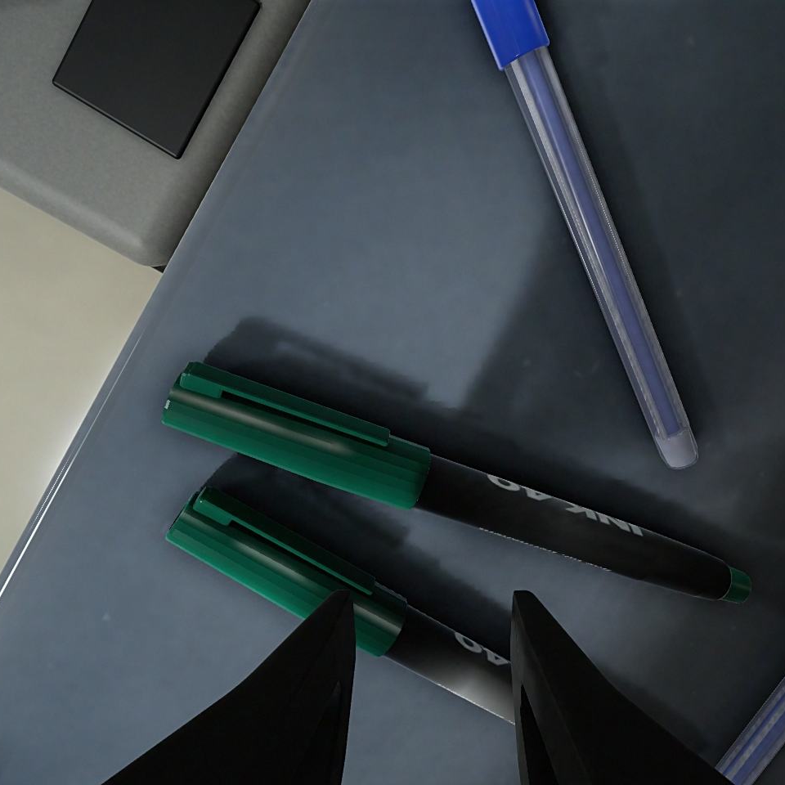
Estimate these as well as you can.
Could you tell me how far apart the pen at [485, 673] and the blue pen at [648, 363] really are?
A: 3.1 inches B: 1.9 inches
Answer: A
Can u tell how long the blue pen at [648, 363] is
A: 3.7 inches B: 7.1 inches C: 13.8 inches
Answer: A
